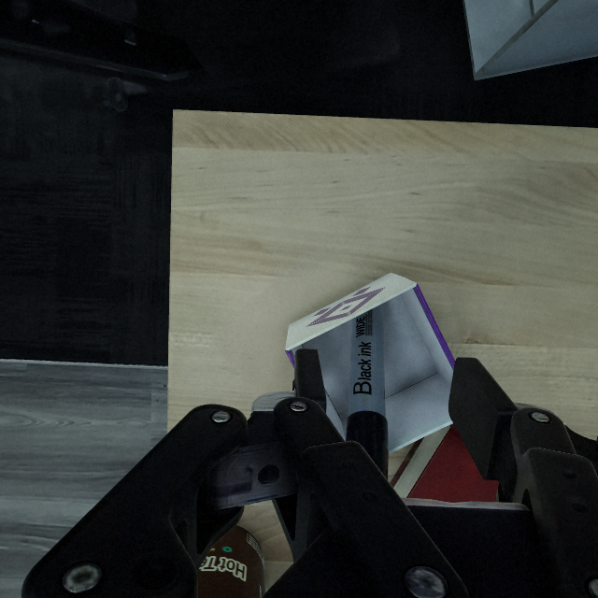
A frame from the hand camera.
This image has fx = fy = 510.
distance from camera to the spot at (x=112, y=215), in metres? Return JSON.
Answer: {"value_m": 1.216}
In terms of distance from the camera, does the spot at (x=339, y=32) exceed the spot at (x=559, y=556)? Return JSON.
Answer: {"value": true}
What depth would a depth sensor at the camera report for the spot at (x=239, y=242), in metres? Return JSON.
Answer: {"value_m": 0.351}
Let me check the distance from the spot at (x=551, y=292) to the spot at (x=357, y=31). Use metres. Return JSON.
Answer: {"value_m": 1.021}
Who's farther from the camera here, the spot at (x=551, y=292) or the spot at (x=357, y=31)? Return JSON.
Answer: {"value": "spot at (x=357, y=31)"}
